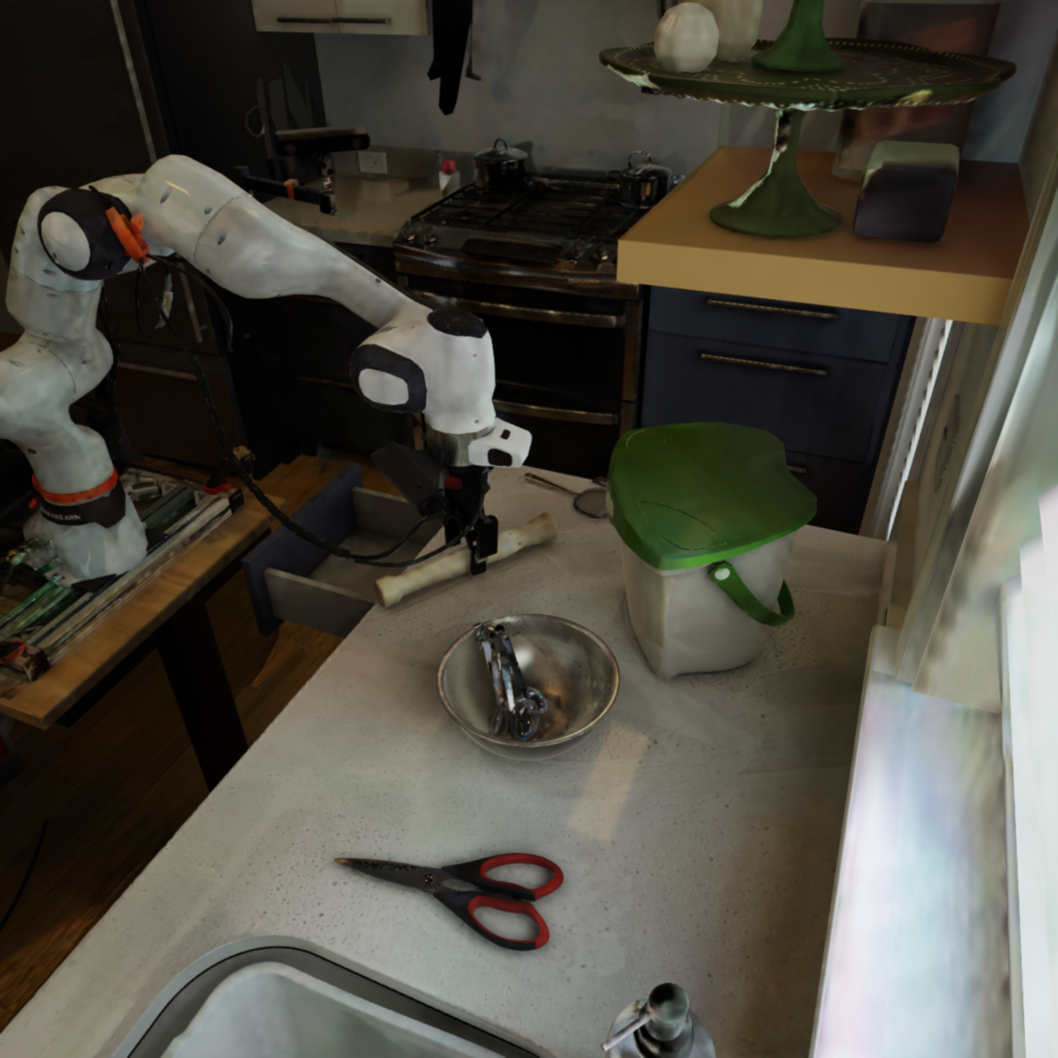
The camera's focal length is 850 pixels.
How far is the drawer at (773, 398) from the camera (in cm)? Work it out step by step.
Real span ≈ 63.9 cm
Endpoints: (643, 381), (875, 412)
Span in the image = √((875 - 643)² + (412 - 381)²) = 234 px
Distance from the camera = focal length · real span / span in the image = 850 · 63.9 / 234 = 232.1 cm
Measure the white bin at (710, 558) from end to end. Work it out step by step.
Real span ≈ 30.4 cm
Endpoints: (699, 422), (734, 669)
Span in the image = √((734 - 699)² + (669 - 422)²) = 249 px
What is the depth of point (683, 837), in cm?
84.5
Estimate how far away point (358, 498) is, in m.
1.515
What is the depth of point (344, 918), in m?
0.781
